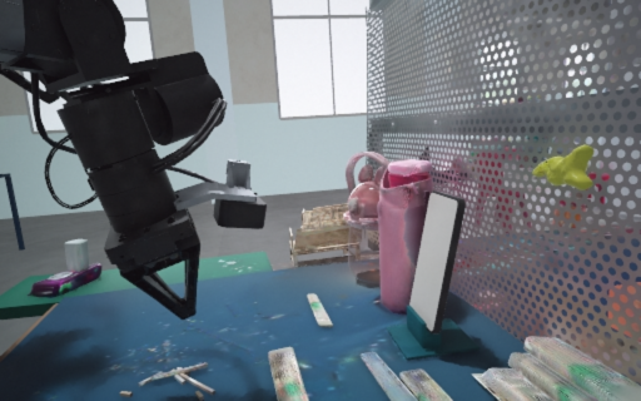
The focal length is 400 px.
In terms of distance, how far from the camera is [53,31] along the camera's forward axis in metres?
0.262

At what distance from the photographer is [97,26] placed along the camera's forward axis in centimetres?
27.6

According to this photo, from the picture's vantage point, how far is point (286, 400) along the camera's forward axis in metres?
0.360

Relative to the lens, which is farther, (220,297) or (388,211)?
(220,297)

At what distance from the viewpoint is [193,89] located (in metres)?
0.351

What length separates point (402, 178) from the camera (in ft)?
1.694

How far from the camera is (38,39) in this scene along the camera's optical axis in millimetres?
256

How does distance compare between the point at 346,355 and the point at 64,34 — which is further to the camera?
the point at 346,355

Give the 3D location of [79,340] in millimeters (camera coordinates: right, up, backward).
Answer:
(-312, -181, -516)

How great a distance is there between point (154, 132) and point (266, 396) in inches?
10.51

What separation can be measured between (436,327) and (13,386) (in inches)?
17.91

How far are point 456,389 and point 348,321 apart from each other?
0.567 ft

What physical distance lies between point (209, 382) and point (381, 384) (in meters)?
0.175

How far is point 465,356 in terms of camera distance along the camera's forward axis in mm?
427

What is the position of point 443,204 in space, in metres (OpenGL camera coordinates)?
(0.135, -0.005, -0.436)

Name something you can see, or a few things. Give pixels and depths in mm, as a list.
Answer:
- wooden chair [298,253]: 756 mm
- phone [448,211]: 423 mm
- white block [78,261]: 721 mm
- teal stand [450,336]: 461 mm

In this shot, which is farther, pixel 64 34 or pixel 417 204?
pixel 417 204

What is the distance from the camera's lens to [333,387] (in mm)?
389
